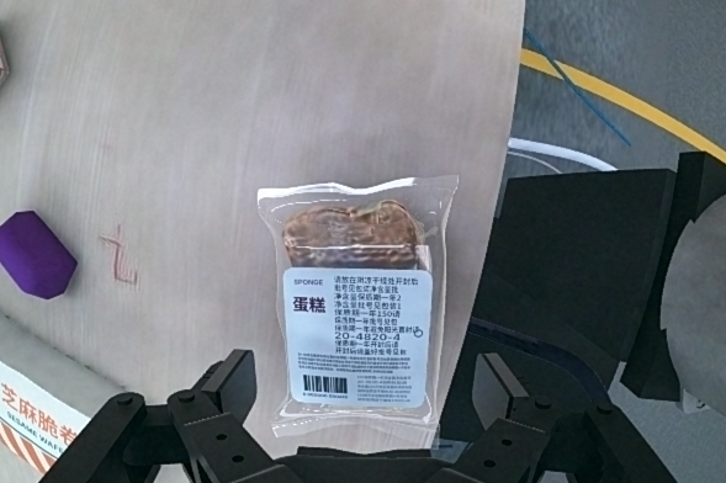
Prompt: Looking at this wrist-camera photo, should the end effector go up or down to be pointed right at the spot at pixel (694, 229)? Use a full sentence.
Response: To line up on the spot at pixel (694, 229), the camera view shows the gripper should go up.

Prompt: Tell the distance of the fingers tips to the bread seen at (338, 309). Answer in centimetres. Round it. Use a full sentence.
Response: The Euclidean distance from the gripper fingertips to the bread seen at (338, 309) is 3cm.

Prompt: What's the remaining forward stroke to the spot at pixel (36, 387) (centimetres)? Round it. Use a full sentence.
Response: The approach-axis offset between the TCP and the spot at pixel (36, 387) is 3cm.

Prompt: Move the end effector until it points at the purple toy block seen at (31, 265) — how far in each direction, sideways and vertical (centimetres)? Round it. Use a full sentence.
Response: Depth aside, aligning with the purple toy block seen at (31, 265) needs a move of 21cm left and 4cm up.

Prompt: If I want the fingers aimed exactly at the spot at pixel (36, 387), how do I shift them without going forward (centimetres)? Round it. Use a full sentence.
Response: Before approaching the spot at pixel (36, 387), the arm must first move 22cm left and 5cm down.

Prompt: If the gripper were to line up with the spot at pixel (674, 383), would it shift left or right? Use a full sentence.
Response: To line up with the spot at pixel (674, 383), the gripper must shift right.

